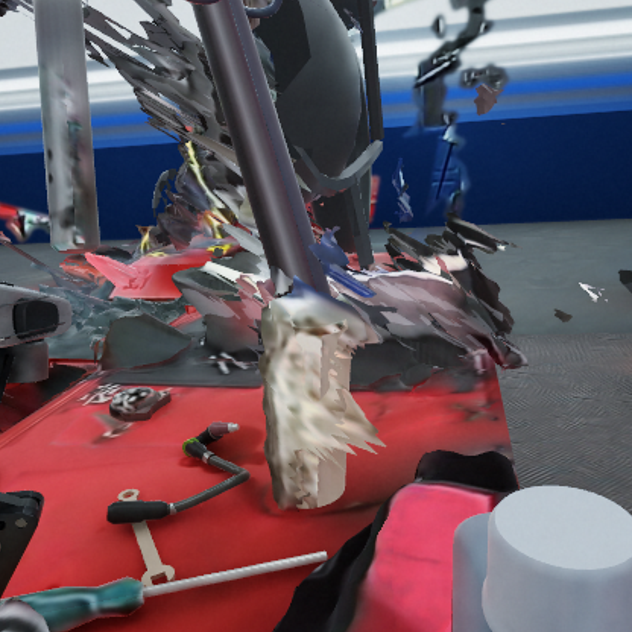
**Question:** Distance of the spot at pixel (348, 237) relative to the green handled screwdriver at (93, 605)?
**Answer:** Roughly 122.9 cm.

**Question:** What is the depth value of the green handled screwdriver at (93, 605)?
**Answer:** Roughly 42.1 cm.

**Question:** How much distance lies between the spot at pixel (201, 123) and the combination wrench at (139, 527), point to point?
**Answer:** Roughly 63.5 cm.

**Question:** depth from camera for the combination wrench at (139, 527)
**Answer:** Roughly 52.7 cm.

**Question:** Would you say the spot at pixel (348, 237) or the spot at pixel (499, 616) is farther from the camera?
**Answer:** The spot at pixel (348, 237).

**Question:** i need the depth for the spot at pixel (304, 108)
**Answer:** Roughly 86.6 cm.

